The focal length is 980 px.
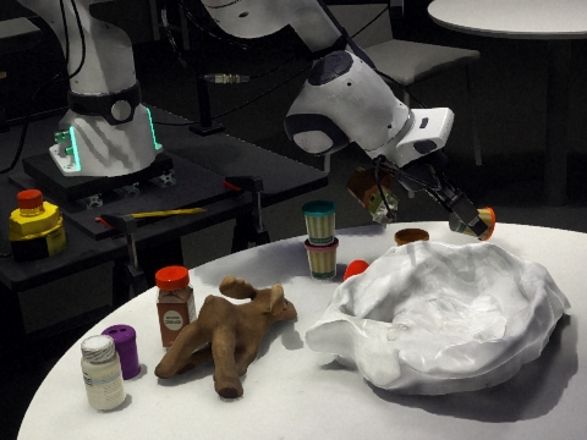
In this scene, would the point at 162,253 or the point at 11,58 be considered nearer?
the point at 162,253

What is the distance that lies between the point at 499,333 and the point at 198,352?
39.0 cm

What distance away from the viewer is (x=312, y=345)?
123.0 cm

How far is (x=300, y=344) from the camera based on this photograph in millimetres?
1303

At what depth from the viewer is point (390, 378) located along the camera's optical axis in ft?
3.764

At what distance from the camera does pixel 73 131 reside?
5.351 feet

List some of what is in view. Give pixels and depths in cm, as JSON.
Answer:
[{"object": "brown toy moose", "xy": [239, 336], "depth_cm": 125.0}, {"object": "striped tub", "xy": [456, 224], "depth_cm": 149.8}, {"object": "pink-lidded modeling clay tub", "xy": [317, 262], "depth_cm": 145.6}, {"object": "pill bottle", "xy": [105, 385], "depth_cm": 117.4}, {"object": "stop button", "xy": [29, 243], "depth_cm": 148.1}, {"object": "white crumpled container", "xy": [385, 318], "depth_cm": 131.2}]

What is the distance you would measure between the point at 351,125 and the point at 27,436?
1.956 ft

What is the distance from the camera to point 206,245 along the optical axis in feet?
11.005

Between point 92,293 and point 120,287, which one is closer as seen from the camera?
point 120,287

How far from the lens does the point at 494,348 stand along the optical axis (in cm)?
109.5

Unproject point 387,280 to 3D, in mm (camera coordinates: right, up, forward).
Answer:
(125, -81, 1319)

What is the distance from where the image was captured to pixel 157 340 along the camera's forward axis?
4.391 ft

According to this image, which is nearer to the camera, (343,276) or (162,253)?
(343,276)

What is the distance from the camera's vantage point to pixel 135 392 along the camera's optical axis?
1220mm

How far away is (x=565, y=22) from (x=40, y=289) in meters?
1.801

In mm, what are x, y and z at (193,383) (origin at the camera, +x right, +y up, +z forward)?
(-125, -205, 1232)

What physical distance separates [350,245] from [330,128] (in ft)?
0.836
